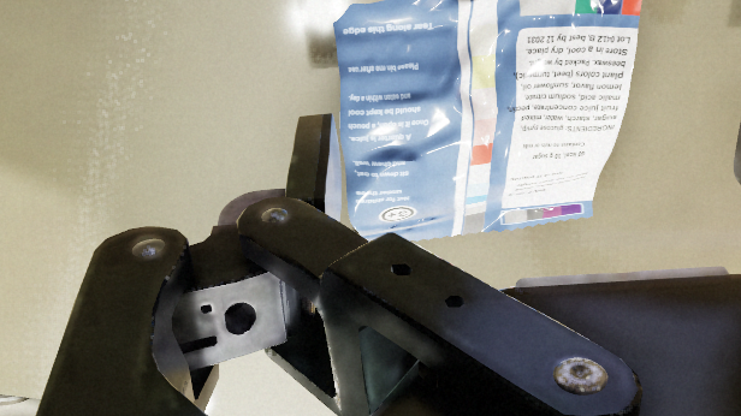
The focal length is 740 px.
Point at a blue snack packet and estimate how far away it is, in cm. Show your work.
Location: (466, 119)
Endpoints: (339, 121), (627, 100)
Size in the image = sqrt((627 - 339)^2 + (121 - 100)^2) = 289 px
Actual size ≈ 6.6 cm
Distance from the camera = focal length * actual size / size in the image = 740 * 6.6 / 289 = 16.9 cm
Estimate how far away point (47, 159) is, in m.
0.182
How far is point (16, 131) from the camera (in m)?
0.175
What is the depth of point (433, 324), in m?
0.085
